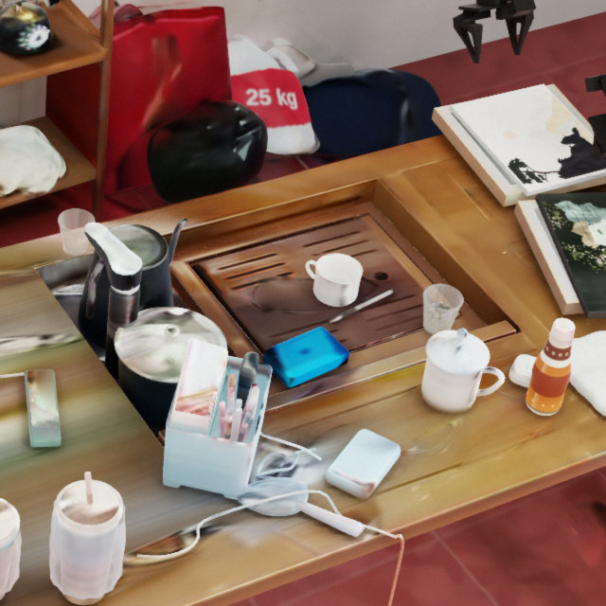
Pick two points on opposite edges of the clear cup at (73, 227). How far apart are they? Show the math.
Real size ≈ 7.5 cm
Endpoints: (67, 253), (79, 208)
Apparent size = sqrt((79 - 67)^2 + (253 - 208)^2) = 47 px
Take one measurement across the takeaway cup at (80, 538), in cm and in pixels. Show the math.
Real size ≈ 9.9 cm
Endpoints: (49, 538), (125, 538)
Apparent size = 125 - 49 = 76 px
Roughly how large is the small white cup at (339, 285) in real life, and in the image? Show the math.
Real size ≈ 9.1 cm
Endpoints: (329, 253), (346, 305)
Apparent size = sqrt((346 - 329)^2 + (305 - 253)^2) = 55 px
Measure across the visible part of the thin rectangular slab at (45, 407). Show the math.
Real size ≈ 4.3 cm
Endpoints: (27, 409), (57, 407)
Apparent size = sqrt((57 - 27)^2 + (409 - 407)^2) = 30 px
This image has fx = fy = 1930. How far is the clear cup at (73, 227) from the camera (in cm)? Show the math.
Depth = focal length * real size / apparent size = 1930 * 7.5 / 47 = 308.0 cm
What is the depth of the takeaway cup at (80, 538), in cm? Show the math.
Depth = focal length * real size / apparent size = 1930 * 9.9 / 76 = 251.4 cm
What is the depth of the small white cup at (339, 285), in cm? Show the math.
Depth = focal length * real size / apparent size = 1930 * 9.1 / 55 = 319.3 cm
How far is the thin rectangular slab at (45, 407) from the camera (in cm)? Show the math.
Depth = focal length * real size / apparent size = 1930 * 4.3 / 30 = 276.6 cm
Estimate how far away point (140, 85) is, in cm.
429.1
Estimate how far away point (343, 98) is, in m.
4.689
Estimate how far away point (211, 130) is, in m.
4.290
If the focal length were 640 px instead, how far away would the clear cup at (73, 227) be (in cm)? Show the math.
Depth = focal length * real size / apparent size = 640 * 7.5 / 47 = 102.1 cm
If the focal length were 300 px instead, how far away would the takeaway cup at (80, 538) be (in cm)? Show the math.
Depth = focal length * real size / apparent size = 300 * 9.9 / 76 = 39.1 cm
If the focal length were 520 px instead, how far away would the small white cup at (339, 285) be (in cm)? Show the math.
Depth = focal length * real size / apparent size = 520 * 9.1 / 55 = 86.0 cm
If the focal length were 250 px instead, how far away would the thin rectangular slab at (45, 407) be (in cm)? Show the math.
Depth = focal length * real size / apparent size = 250 * 4.3 / 30 = 35.8 cm
